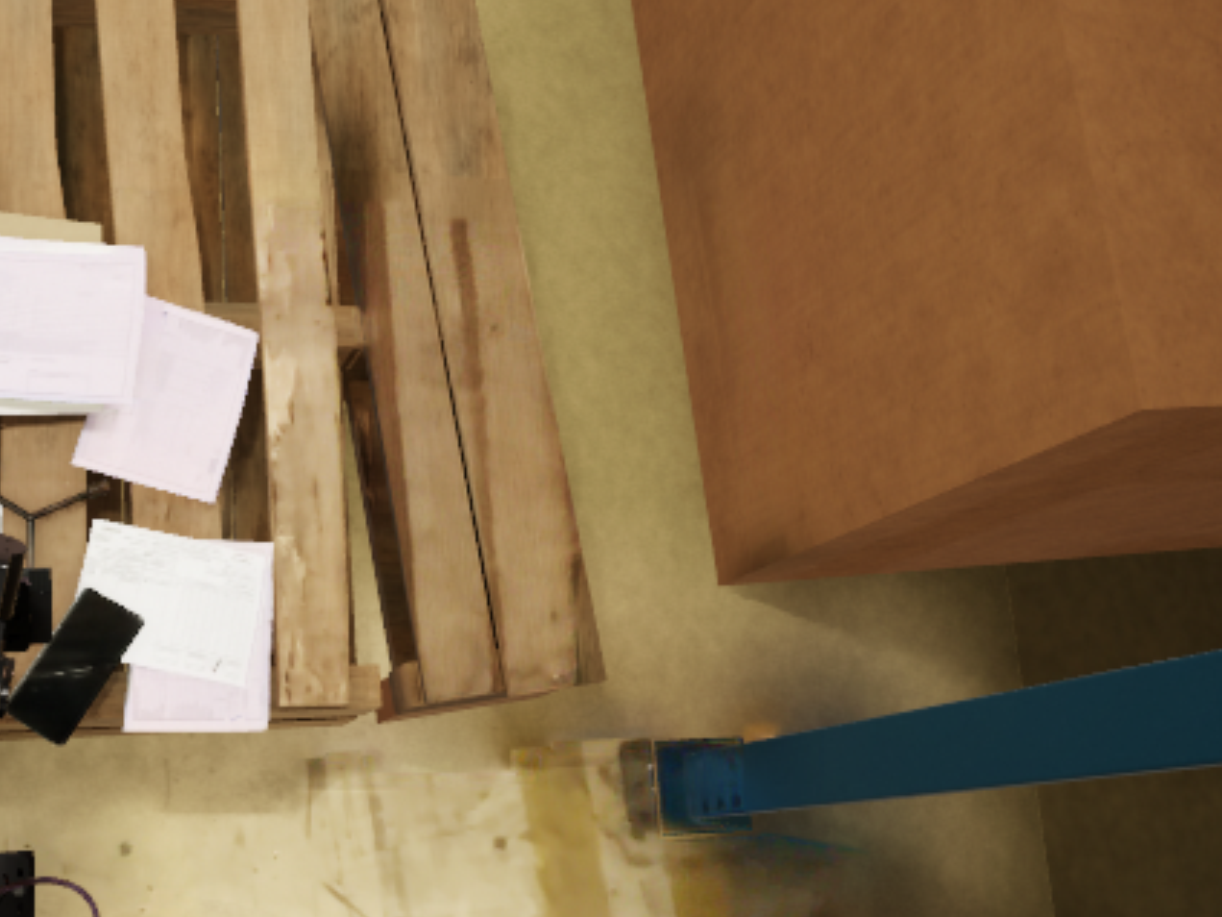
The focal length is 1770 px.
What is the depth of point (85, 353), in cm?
198.0
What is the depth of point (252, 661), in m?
1.972
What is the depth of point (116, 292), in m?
2.013
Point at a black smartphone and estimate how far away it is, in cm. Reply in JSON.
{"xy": [96, 621], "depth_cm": 193.5}
